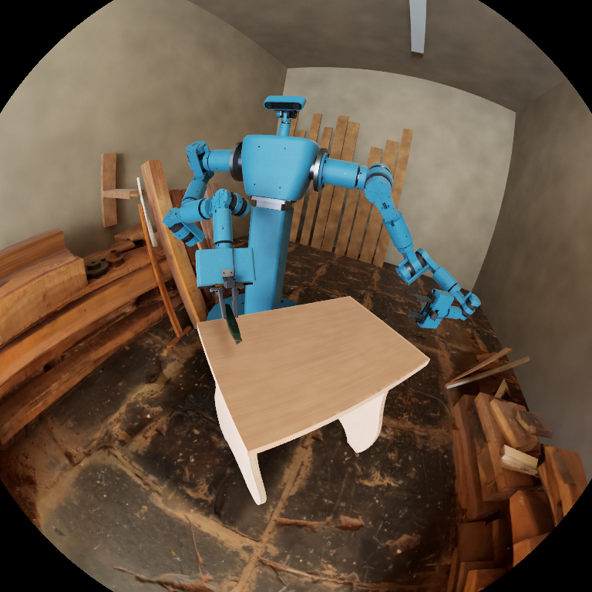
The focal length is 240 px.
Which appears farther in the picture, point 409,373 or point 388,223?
point 388,223

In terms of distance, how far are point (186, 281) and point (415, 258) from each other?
122.5cm

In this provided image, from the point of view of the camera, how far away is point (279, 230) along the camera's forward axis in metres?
0.897

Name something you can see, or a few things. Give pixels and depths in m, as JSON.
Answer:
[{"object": "cream curved wooden stool", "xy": [327, 363], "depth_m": 0.571}, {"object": "wooden beam", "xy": [133, 323], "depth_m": 1.151}, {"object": "thick wooden block", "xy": [35, 297], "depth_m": 0.552}]

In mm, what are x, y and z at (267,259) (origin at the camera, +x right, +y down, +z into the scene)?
(-114, -149, 962)

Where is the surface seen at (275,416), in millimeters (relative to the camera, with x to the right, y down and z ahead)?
(-39, 231, 418)

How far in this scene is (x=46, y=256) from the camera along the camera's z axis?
33.05 inches

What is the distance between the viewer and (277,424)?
40.3 centimetres

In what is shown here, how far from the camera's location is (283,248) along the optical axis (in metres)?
0.979

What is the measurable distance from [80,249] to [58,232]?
1.688 ft

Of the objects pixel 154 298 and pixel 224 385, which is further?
pixel 154 298

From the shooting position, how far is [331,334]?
681 millimetres

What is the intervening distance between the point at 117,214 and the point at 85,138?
2.405ft

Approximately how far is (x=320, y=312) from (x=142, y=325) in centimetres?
110.4

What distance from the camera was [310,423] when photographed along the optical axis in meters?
0.414

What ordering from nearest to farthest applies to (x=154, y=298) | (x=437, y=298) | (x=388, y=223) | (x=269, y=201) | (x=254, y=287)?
1. (x=437, y=298)
2. (x=388, y=223)
3. (x=269, y=201)
4. (x=254, y=287)
5. (x=154, y=298)

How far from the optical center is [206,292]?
1505mm

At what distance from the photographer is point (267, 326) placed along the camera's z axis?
0.670m
